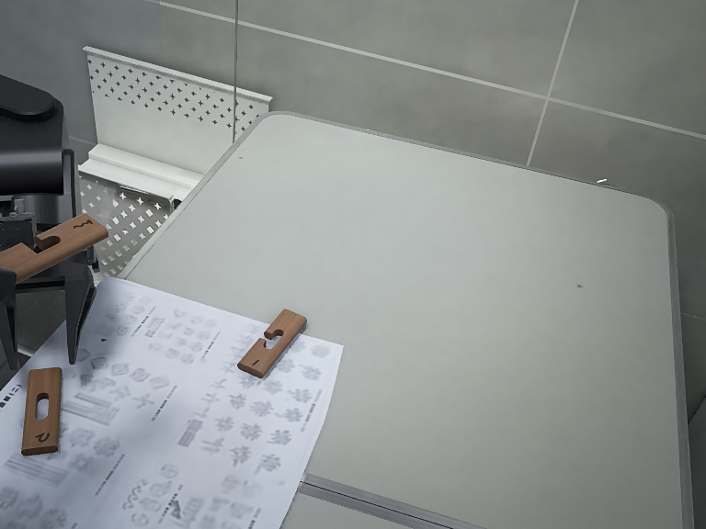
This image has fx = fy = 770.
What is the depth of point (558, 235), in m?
0.971
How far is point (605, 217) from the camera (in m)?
1.014
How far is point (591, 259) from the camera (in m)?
0.940
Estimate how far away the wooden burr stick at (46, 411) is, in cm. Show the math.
Real size ≈ 2.9 cm
Opposite edges: (24, 410), (59, 412)
Size in pixels = sqrt((59 - 24)^2 + (412 - 410)^2) = 35 px
Distance from the camera = focal length * real size / size in pixels = 770 * 2.9 / 35 = 63.8 cm
